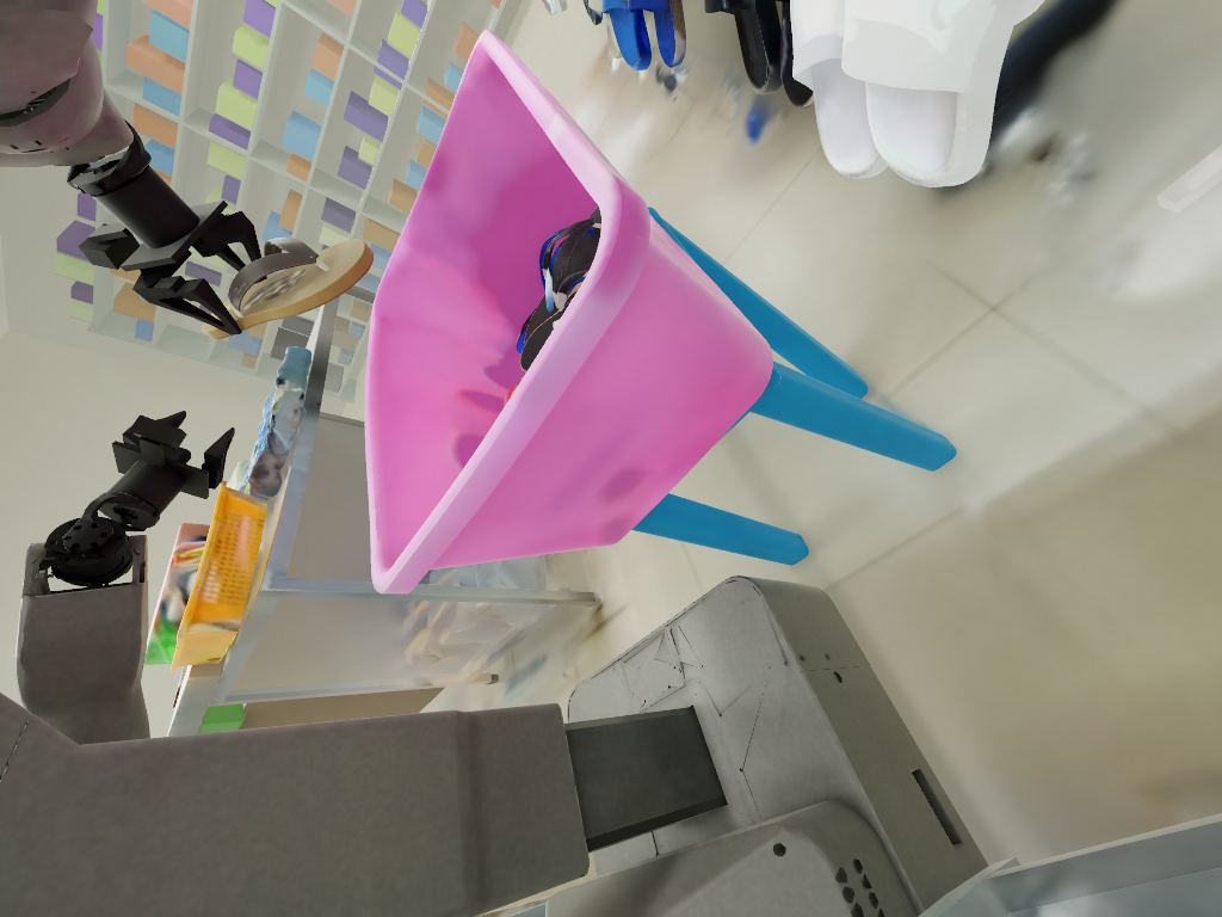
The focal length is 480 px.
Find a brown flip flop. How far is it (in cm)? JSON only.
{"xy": [307, 290], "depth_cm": 49.8}
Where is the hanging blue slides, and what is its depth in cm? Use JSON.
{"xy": [670, 22], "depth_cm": 85.4}
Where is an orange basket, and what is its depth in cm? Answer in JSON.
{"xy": [207, 632], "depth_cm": 81.2}
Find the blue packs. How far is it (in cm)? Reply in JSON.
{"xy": [284, 423], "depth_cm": 99.1}
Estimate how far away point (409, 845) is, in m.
0.38
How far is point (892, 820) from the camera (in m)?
0.50
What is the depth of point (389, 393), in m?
0.60
